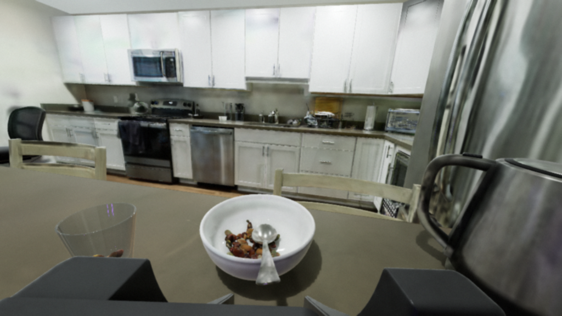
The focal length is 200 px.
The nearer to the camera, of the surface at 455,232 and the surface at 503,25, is the surface at 455,232.
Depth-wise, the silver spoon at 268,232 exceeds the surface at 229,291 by 6.9 cm.
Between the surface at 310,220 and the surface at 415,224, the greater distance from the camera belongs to the surface at 415,224.
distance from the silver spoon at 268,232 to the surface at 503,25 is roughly 96.2 cm
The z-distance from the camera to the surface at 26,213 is 39.3 cm.
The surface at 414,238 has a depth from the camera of 37.5 cm.
